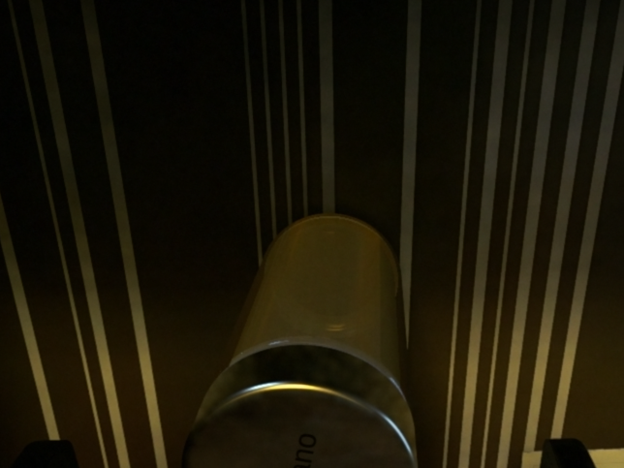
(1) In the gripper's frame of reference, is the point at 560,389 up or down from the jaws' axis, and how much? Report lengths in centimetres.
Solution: It's 4.4 centimetres down in the gripper's frame.
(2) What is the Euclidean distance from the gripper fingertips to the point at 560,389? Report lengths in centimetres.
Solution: I'd put it at 11.7 centimetres.
